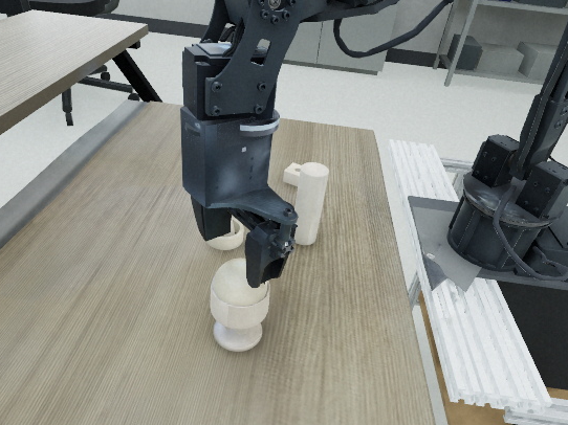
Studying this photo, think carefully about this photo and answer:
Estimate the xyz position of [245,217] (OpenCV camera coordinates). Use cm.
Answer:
(-2.5, 0.3, 26.8)

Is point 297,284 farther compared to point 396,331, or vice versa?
point 297,284

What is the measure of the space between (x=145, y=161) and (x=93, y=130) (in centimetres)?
13.7

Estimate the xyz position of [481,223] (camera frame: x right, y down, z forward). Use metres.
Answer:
(0.216, 0.012, 0.460)

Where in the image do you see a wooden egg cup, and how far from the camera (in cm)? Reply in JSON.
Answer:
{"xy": [231, 333], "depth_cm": 34.5}

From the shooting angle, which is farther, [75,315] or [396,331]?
[396,331]

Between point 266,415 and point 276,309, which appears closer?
point 266,415

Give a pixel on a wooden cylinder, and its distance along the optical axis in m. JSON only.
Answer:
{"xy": [313, 187], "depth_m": 0.423}

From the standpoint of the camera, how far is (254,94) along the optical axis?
0.21 metres

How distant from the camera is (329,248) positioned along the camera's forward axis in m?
0.47

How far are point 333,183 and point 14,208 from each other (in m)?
0.40

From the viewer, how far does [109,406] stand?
0.962ft

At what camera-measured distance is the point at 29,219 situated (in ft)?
1.50

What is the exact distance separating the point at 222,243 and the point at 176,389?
16.6 centimetres

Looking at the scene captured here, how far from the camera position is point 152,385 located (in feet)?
1.02

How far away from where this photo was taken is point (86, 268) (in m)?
0.40

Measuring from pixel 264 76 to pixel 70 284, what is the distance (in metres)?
0.29

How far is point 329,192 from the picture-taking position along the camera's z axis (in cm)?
56.8

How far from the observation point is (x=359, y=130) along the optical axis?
2.466ft
